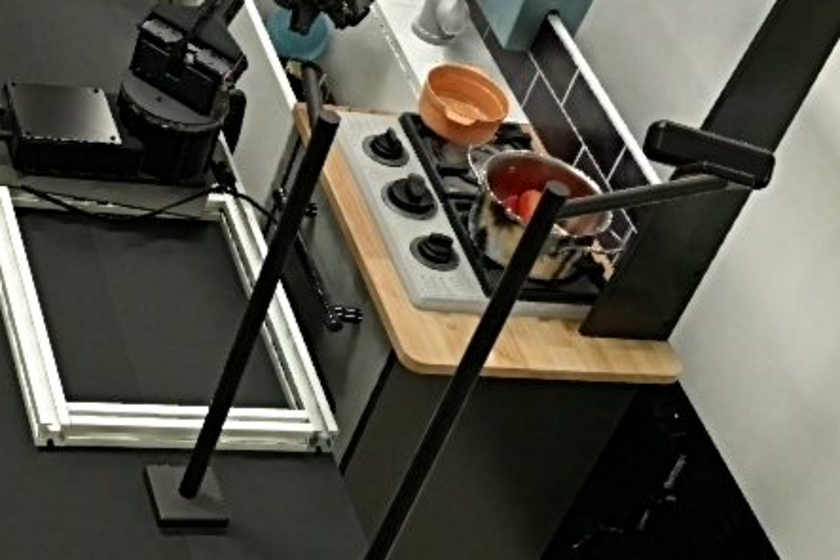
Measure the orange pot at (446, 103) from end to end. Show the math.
Physical size ≈ 8.8 cm
Edge pixels: (423, 84), (501, 123)
Size in pixels = √((501 − 423)² + (123 − 84)²) = 87 px
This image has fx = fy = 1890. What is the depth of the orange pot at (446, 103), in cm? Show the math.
Depth = focal length × physical size ÷ size in pixels = 1890 × 8.8 ÷ 87 = 191.2 cm
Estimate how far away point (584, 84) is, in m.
1.935
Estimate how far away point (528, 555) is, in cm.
202.8
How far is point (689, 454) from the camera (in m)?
2.095
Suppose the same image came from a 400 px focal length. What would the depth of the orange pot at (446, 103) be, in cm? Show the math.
Depth = focal length × physical size ÷ size in pixels = 400 × 8.8 ÷ 87 = 40.5 cm
